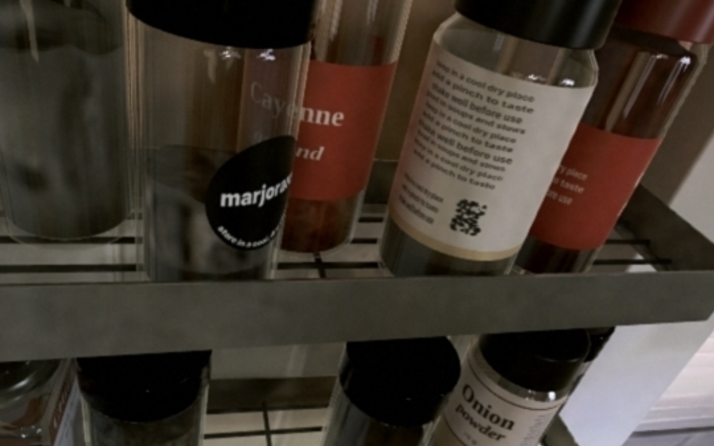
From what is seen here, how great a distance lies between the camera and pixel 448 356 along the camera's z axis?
21.2 cm

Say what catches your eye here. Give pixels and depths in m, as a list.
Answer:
- spice jar (493, 162): 0.150 m
- marjoram jar (202, 142): 0.123 m

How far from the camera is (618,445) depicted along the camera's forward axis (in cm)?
37.0

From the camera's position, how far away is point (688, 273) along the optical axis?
199 millimetres

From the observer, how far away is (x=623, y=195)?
185mm

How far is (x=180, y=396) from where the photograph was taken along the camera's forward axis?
0.18 metres

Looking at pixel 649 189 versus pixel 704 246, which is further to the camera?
pixel 649 189

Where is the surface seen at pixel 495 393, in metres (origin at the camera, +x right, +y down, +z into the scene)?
(0.054, 0.067, 0.215)

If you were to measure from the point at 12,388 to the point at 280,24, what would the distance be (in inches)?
4.89

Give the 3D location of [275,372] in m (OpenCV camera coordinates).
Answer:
(-0.042, 0.078, 0.284)

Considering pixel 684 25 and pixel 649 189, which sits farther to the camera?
pixel 649 189

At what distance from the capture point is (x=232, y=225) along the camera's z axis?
137mm

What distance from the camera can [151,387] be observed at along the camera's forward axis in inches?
6.71

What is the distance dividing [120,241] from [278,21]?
9.7cm

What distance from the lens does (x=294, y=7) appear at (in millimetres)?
115

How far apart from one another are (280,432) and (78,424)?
3.97 inches

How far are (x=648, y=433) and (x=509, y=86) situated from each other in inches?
23.64

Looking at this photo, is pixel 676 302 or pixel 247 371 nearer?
pixel 676 302
